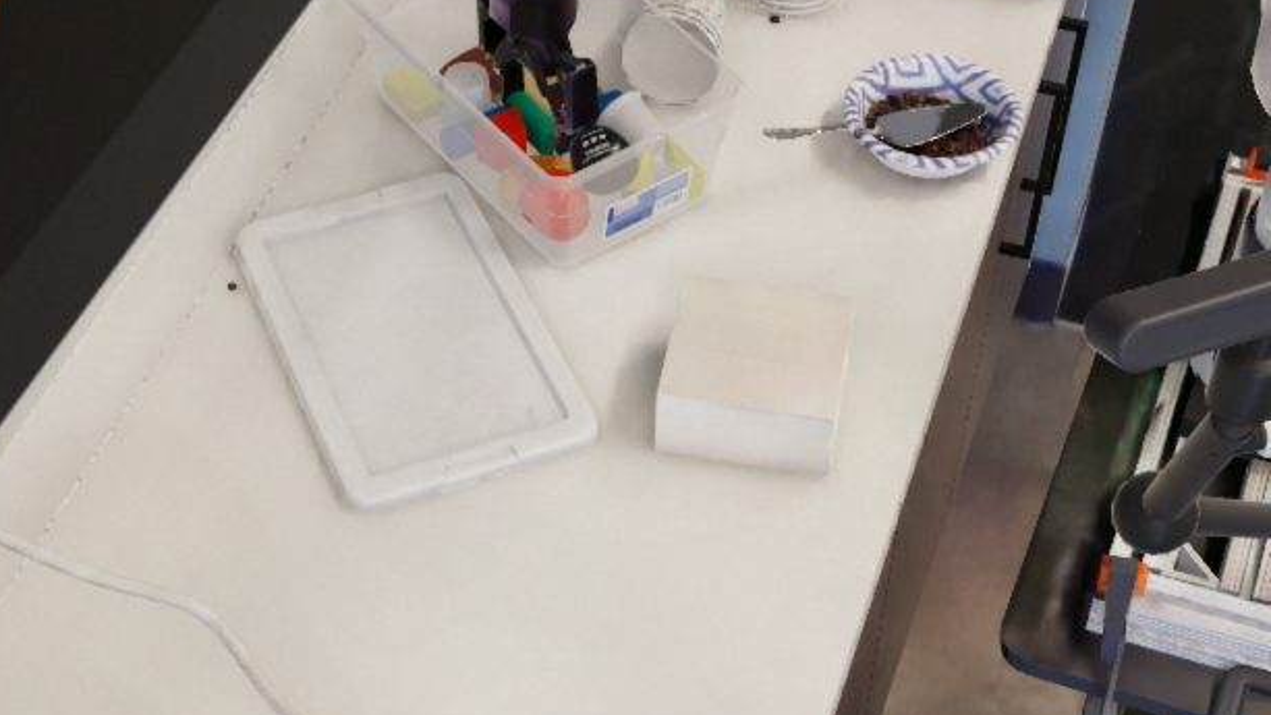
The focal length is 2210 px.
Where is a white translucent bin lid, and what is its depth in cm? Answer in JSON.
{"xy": [382, 384], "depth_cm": 172.7}
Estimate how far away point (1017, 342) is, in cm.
294.1
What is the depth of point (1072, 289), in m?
3.00
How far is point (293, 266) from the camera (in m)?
1.82
